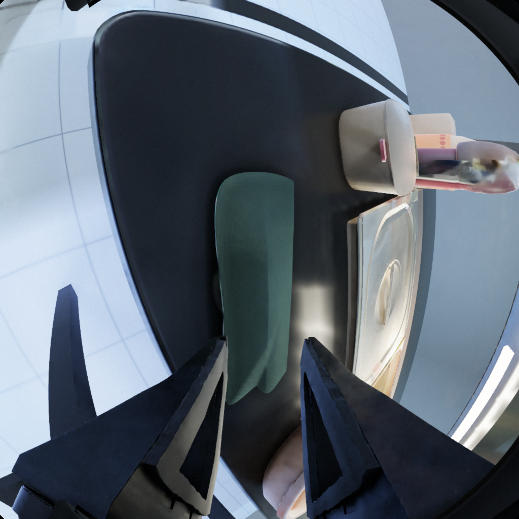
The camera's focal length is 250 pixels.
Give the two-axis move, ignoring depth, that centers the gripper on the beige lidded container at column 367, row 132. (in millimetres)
98 to the right, 98 up

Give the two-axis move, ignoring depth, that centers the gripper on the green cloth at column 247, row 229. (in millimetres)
13 to the left, 19 up

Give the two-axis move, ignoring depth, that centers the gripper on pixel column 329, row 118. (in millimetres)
65 to the right, 111 up

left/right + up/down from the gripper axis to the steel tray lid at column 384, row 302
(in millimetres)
215 to the right, 172 down

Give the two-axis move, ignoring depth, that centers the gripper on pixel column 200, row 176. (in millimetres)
42 to the left, 56 up

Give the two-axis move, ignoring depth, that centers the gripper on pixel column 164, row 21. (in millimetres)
67 to the left, 171 up

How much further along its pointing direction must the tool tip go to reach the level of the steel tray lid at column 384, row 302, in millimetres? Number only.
278

